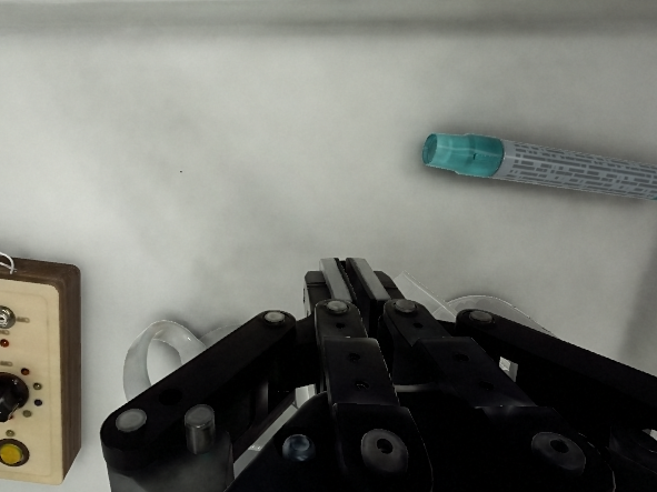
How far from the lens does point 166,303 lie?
0.26 meters

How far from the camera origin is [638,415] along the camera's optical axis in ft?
0.33

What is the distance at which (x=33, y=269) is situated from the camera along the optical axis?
22.4 centimetres

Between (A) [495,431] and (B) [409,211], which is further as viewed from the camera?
(B) [409,211]

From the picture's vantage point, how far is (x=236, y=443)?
9.9 centimetres

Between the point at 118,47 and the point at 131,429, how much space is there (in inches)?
7.98

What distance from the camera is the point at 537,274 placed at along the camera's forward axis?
0.29m

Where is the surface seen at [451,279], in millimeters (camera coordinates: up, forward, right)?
(-19, 284, 71)

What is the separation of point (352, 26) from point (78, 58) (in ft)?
0.47

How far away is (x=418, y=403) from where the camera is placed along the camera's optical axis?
0.09 m

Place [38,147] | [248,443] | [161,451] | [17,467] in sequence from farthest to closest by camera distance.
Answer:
[17,467] > [38,147] > [248,443] > [161,451]

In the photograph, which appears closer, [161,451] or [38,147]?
[161,451]

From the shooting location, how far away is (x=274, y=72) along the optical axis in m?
0.22

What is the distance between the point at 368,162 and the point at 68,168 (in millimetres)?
172

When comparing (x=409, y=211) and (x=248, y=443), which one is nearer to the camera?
(x=248, y=443)

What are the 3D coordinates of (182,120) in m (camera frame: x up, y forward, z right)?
(0.069, 0.223, -0.081)

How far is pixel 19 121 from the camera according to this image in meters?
0.21

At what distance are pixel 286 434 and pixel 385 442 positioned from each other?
0.02 m

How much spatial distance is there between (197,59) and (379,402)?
197 mm

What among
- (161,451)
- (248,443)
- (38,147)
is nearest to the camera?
(161,451)

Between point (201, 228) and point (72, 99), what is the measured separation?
0.10 metres

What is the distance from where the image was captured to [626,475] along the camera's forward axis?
0.08 m

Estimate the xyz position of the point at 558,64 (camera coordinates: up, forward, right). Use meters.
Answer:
(0.094, 0.247, 0.114)
